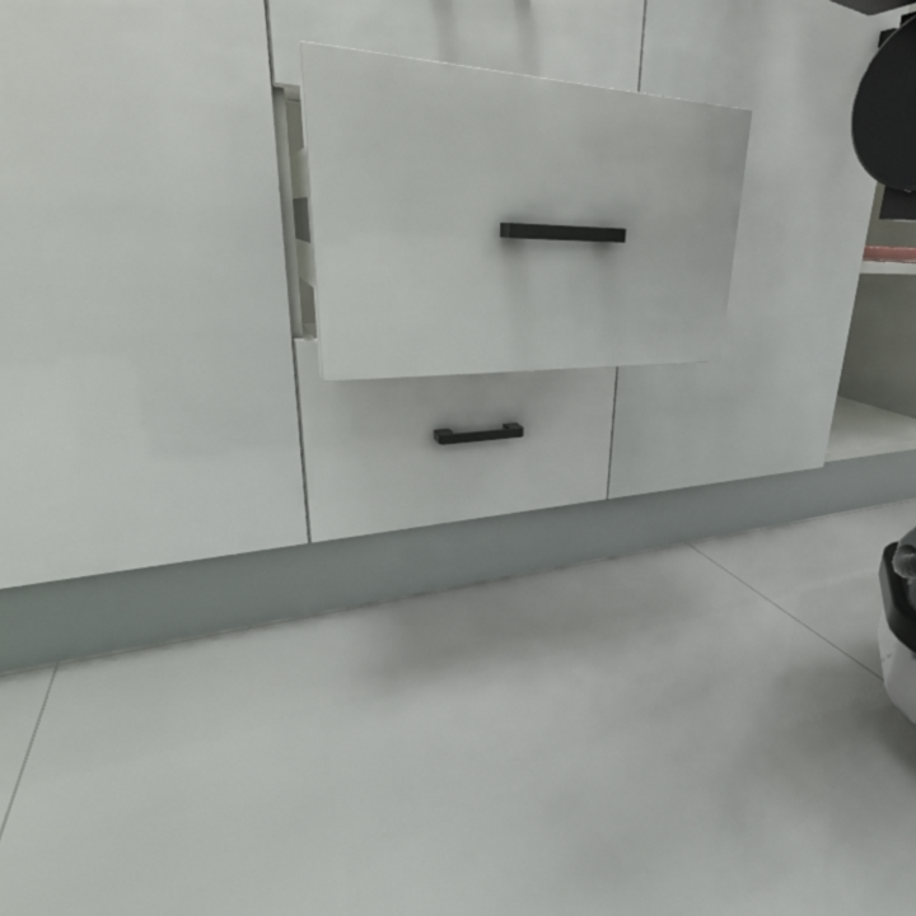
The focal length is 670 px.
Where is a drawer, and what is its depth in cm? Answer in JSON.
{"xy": [496, 269], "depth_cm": 53.1}
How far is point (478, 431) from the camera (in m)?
0.755
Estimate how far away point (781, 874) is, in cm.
50.4
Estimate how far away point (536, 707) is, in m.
0.666
